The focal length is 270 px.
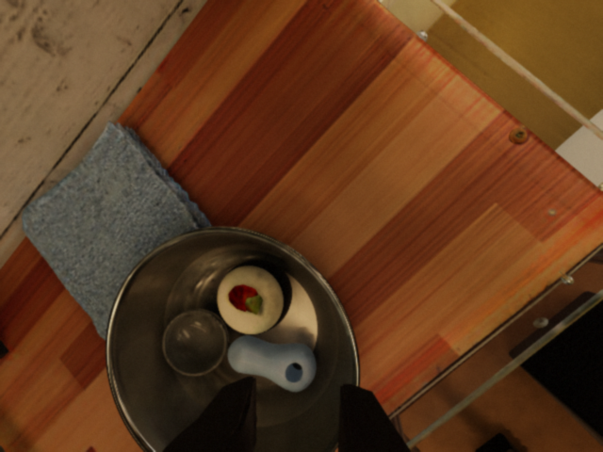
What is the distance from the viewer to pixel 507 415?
46.0 centimetres

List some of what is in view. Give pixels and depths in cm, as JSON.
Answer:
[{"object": "sushi roll", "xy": [246, 298], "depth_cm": 12.8}, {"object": "measuring scoop", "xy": [192, 336], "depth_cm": 16.3}]

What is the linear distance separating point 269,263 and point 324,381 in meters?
0.068

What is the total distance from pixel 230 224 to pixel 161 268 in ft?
0.146

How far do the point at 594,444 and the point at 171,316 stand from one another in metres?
0.679

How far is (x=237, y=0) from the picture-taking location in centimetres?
16.0

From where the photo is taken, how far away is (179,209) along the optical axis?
0.518 ft

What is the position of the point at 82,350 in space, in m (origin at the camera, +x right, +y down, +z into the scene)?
(-0.149, 0.085, 0.186)

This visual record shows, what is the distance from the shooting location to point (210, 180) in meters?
0.166

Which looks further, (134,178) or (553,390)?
(553,390)

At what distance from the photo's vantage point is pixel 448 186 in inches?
5.58

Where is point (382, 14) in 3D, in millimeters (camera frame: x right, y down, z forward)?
(43, -112, 146)

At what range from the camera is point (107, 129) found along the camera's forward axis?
16.0 centimetres

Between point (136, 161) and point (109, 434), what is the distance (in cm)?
18.2

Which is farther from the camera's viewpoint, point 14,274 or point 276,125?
point 14,274

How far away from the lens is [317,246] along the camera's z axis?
0.155 metres

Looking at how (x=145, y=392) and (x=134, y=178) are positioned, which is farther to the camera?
(x=134, y=178)

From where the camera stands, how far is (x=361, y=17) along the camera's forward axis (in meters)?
0.148
